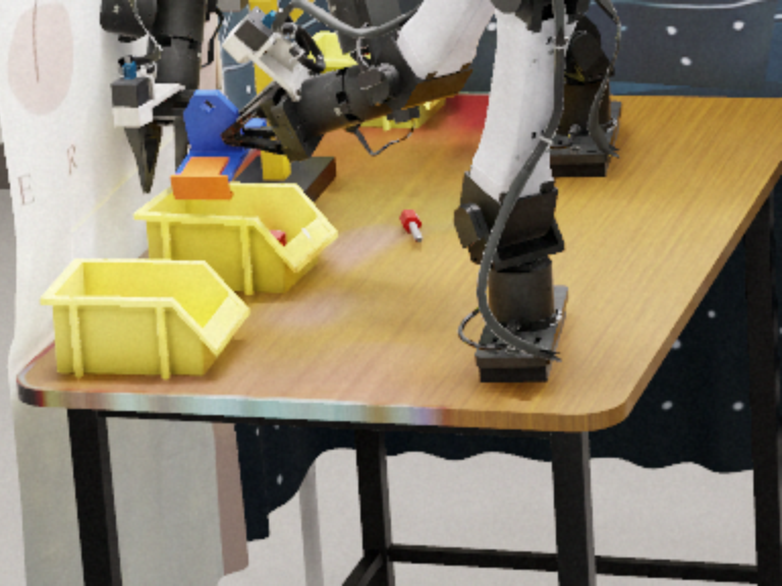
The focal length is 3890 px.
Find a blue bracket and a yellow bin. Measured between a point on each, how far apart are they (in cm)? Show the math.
Blue bracket: pixel (196, 167), depth ≈ 386.8 cm
Yellow bin: pixel (194, 304), depth ≈ 378.0 cm
Offset across the image ≈ 13.5 cm
Depth offset = 386.8 - 378.0 = 8.8 cm
Distance = sqrt(offset across the image^2 + depth offset^2) = sqrt(13.5^2 + 8.8^2) = 16.1 cm
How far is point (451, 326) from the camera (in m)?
3.77
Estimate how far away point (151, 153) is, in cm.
400.6
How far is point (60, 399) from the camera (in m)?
3.69
